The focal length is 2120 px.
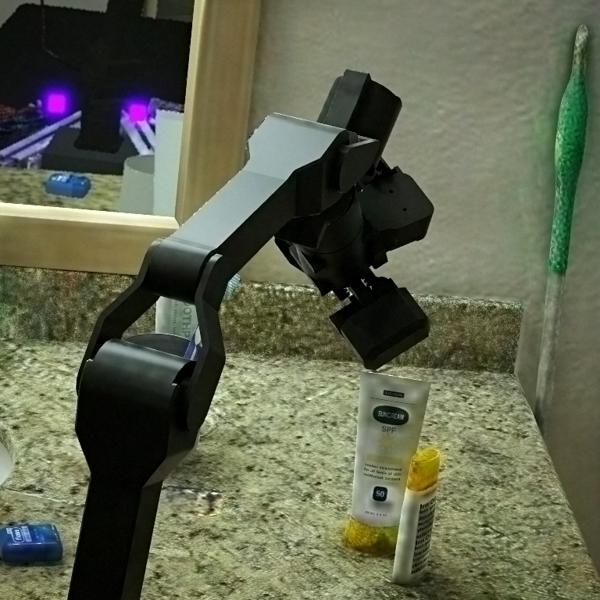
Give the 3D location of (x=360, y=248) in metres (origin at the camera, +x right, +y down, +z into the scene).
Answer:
(0.047, -0.041, 1.657)

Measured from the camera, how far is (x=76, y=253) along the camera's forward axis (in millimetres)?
2201

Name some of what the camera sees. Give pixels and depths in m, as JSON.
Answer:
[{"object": "blue floss container", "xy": [48, 539], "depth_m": 1.796}, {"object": "mop", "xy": [573, 123], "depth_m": 2.160}, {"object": "white tube", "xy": [398, 420], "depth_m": 1.841}]

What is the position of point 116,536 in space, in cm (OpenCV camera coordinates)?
(-12.1, 15.6, 140.0)

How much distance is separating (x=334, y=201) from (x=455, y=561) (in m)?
0.454

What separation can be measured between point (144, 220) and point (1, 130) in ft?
0.568

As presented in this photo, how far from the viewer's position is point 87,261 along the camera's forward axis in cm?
220.5

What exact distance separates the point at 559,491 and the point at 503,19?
48.5cm

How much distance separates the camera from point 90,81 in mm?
2149

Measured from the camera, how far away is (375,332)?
1.662 meters

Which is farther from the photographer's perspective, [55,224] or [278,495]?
[55,224]

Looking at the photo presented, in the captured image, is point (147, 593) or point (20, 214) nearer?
point (147, 593)

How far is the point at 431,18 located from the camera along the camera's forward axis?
215.0 cm

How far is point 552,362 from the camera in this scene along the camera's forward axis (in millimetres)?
2219

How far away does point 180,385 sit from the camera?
4.529ft

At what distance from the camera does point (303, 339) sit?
2.256 metres

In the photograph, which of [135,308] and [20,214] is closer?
[135,308]

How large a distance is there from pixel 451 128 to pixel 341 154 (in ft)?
2.211
